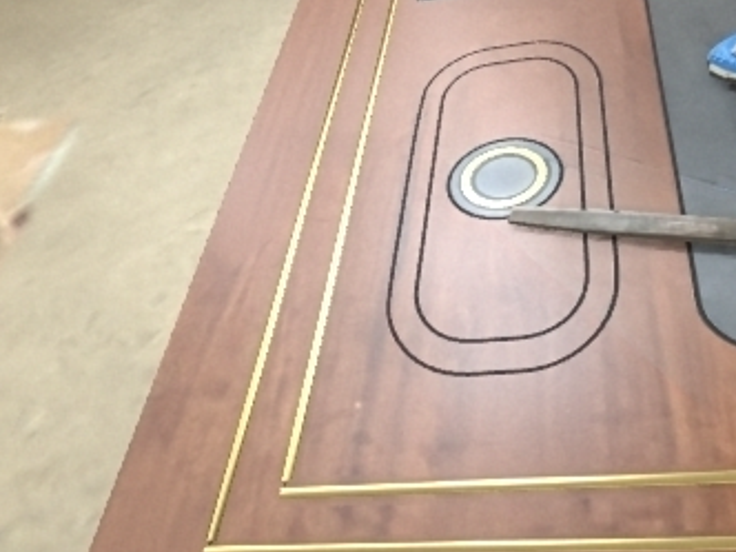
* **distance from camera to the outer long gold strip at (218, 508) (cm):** 65.6
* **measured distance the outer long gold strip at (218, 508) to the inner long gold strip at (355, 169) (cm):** 40.1
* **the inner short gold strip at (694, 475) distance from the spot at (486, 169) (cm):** 39.5
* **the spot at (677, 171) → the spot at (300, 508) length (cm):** 47.2
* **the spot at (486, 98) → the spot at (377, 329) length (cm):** 34.0
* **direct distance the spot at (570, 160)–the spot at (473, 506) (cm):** 38.4
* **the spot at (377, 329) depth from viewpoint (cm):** 72.7
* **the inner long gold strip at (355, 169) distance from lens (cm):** 88.5
